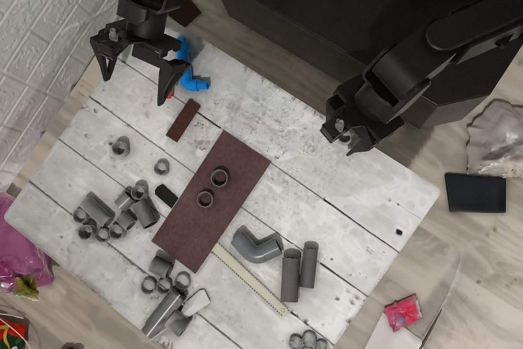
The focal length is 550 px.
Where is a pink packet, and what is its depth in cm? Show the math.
Position in the image: (398, 314)
Edge pixels: (388, 320), (419, 306)
Apparent span = √((419 − 388)² + (320 − 306)²) = 34 px
Real span ≈ 6.9 cm
Depth = focal length × real span ÷ apparent span = 550 × 6.9 ÷ 34 = 111.6 cm
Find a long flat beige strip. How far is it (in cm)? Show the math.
Position in the image: (219, 251)
Edge pixels: (214, 246), (285, 313)
Apparent span = √((285 − 214)² + (313 − 246)²) = 98 px
Real span ≈ 16.1 cm
Depth = focal length × real span ÷ apparent span = 550 × 16.1 ÷ 98 = 90.4 cm
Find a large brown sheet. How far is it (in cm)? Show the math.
Position in the image: (245, 167)
Edge pixels: (173, 257), (247, 145)
Apparent span = √((247 − 173)² + (257 − 145)²) = 134 px
Real span ≈ 22.9 cm
Depth = focal length × real span ÷ apparent span = 550 × 22.9 ÷ 134 = 94.0 cm
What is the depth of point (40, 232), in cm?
98.1
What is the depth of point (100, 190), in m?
0.972
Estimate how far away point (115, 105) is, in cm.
98.5
